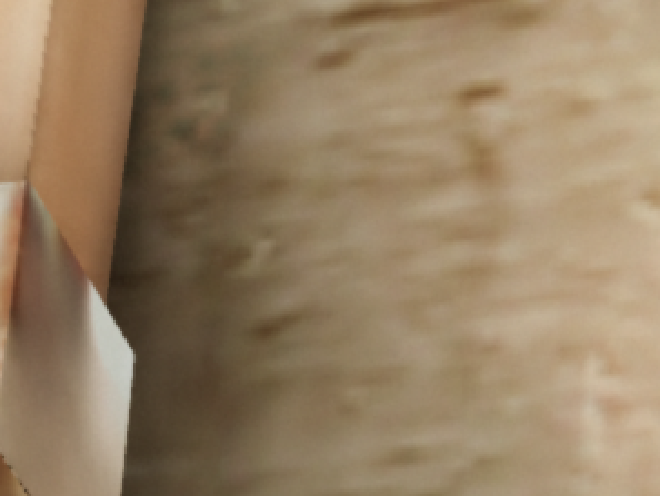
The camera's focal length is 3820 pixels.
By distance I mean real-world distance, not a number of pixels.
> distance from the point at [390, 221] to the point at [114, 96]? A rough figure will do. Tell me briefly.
Around 4 cm.
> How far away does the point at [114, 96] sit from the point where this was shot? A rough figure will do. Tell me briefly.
Maybe 51 cm.
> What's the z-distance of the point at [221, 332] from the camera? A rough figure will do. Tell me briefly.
Depth: 49 cm.
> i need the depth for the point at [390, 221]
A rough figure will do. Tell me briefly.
49 cm or so.
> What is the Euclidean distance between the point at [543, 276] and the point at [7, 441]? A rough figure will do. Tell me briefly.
roughly 9 cm
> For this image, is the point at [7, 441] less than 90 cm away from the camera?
Yes
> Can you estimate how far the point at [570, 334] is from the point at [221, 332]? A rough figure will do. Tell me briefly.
Somewhere around 5 cm.
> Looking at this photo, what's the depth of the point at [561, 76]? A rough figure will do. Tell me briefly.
It's 50 cm away.
